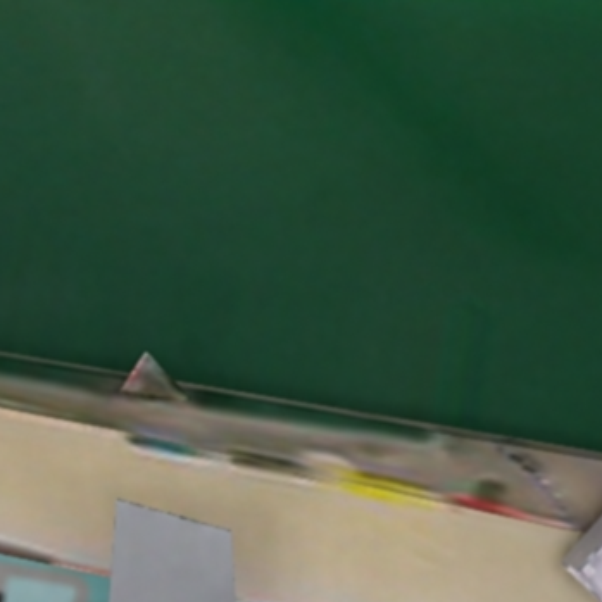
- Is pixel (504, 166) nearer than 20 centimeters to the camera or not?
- No.
